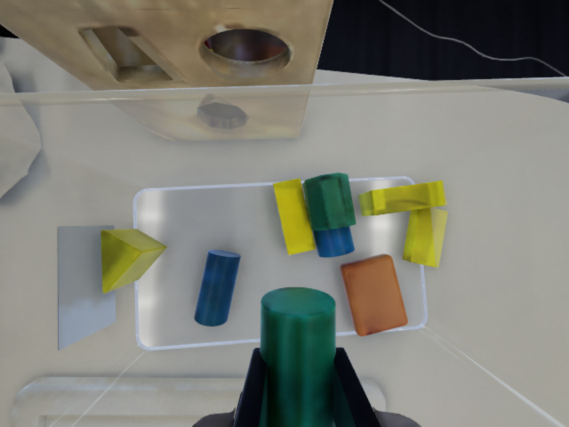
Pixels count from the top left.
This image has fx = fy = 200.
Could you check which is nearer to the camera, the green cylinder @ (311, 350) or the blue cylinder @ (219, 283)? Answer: The green cylinder.
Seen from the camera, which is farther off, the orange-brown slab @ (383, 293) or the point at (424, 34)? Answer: The point at (424, 34).
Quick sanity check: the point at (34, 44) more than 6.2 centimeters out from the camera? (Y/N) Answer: Y.
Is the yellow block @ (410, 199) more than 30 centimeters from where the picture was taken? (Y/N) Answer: N.
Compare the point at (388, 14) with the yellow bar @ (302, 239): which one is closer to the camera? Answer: The yellow bar @ (302, 239).
